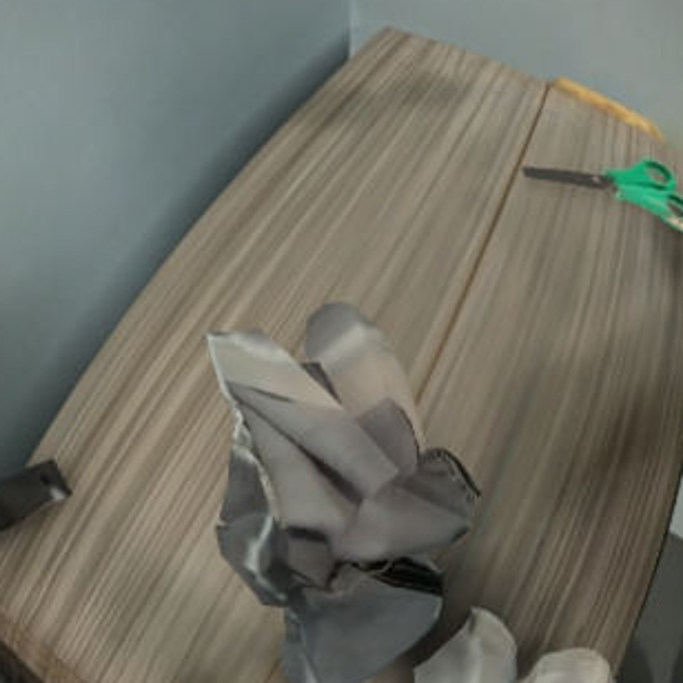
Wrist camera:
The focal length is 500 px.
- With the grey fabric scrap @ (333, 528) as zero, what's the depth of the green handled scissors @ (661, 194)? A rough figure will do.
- 0.16m
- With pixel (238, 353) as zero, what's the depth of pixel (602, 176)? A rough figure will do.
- 0.14m
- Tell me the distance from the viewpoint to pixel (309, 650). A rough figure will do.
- 0.16m
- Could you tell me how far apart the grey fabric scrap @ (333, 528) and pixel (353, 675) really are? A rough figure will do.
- 0.08m
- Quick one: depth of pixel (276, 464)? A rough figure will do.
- 0.15m
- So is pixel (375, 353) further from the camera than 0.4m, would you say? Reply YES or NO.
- NO
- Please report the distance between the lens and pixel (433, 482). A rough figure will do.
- 0.17m
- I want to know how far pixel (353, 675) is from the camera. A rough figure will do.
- 0.16m
